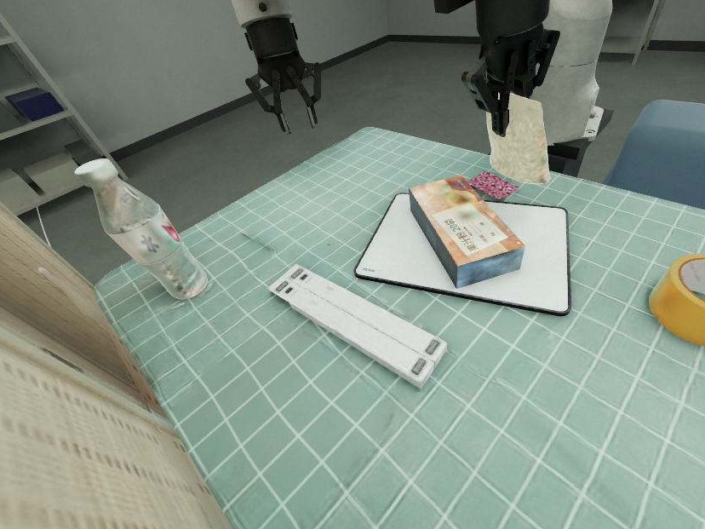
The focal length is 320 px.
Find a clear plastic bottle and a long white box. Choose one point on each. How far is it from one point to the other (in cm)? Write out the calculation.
Clear plastic bottle: at (131, 219), depth ≈ 39.9 cm
Long white box: at (358, 328), depth ≈ 41.2 cm
Difference in the image plane ≈ 30.9 cm
Depth difference = 41.2 − 39.9 = 1.3 cm
Straight-line distance = √(difference in the image plane² + depth difference²) = √(30.9² + 1.3²) = 30.9 cm
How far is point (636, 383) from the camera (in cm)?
34.0
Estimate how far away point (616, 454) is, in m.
0.300
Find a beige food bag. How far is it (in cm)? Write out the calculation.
Location: (522, 152)
Opposite edges: (510, 93), (522, 182)
Span in pixels = √((522 − 510)² + (182 − 93)²) = 90 px
Actual span ≈ 12.7 cm
Distance from the camera = focal length × actual span / span in pixels = 320 × 12.7 / 90 = 45.2 cm
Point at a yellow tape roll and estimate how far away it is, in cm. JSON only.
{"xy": [697, 325], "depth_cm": 34.7}
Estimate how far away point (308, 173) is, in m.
0.749
